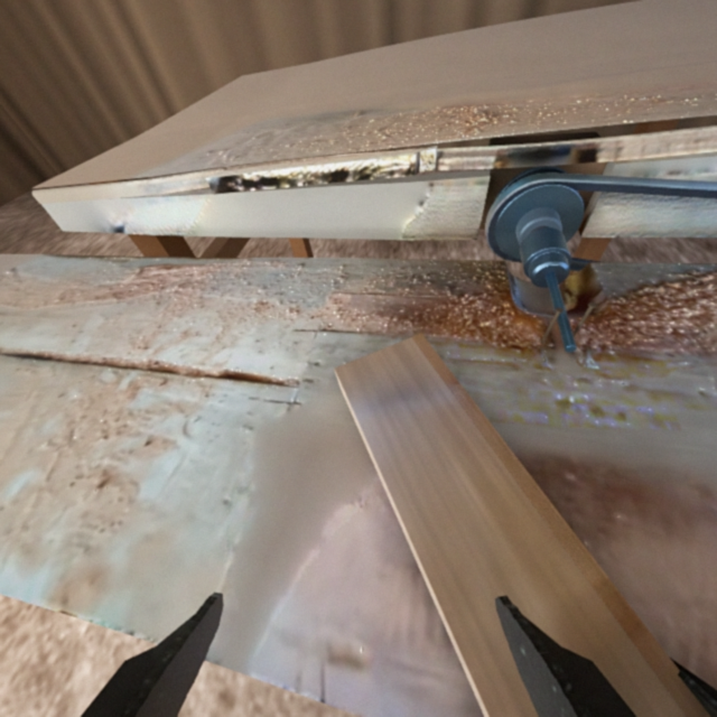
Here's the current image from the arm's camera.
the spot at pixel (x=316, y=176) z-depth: 0.39 metres
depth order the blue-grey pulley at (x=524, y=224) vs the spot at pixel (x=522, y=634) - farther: the blue-grey pulley at (x=524, y=224)
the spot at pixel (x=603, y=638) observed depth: 0.14 metres
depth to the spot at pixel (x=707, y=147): 0.31 metres
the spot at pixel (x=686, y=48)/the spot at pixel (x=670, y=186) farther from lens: the spot at pixel (x=686, y=48)
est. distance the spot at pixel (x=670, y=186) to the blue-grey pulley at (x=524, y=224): 0.13 metres
